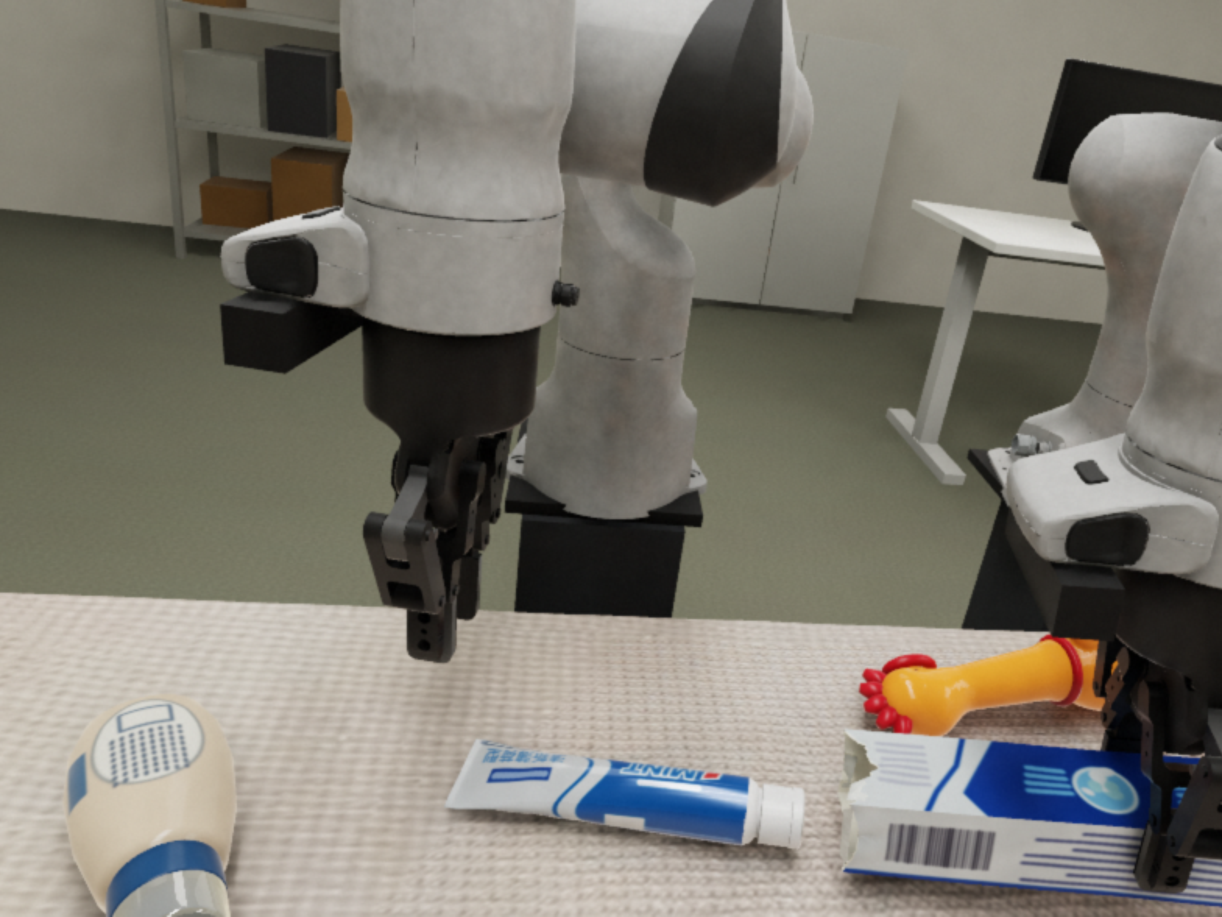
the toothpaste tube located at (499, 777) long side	16.3 cm.
